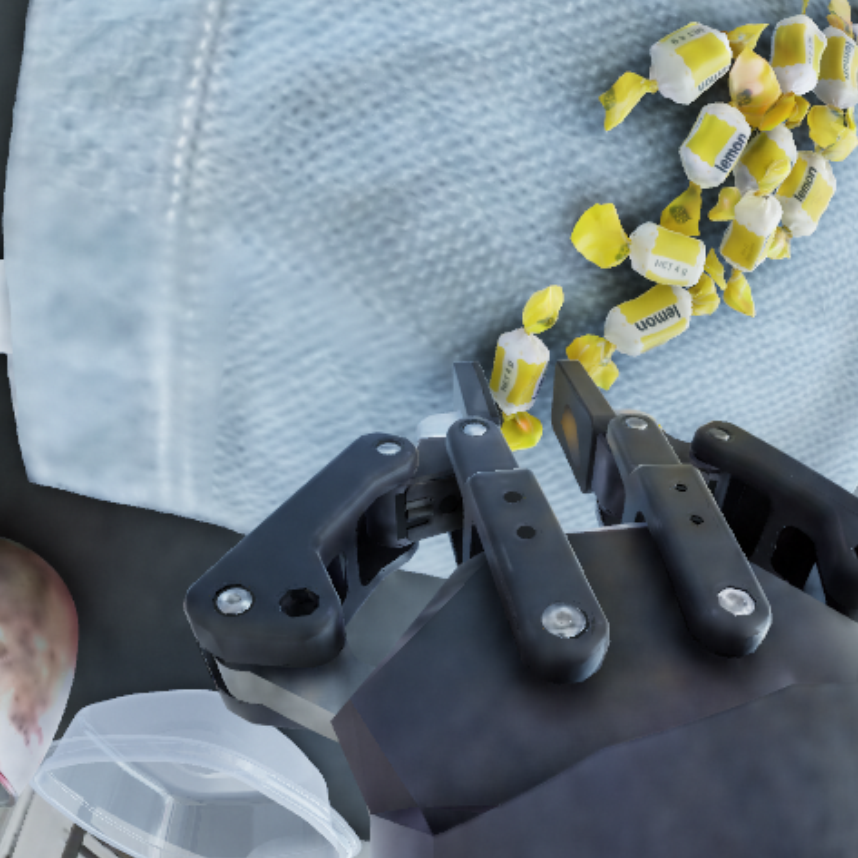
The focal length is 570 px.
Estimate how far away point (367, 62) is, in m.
0.13
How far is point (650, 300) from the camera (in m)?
0.15
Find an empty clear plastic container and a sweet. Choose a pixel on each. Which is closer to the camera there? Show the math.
Empty clear plastic container: at (214, 777), depth ~ 30.8 cm
Sweet: at (525, 376), depth ~ 15.3 cm
Comparison: 15.3 < 30.8
Answer: sweet
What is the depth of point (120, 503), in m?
0.19
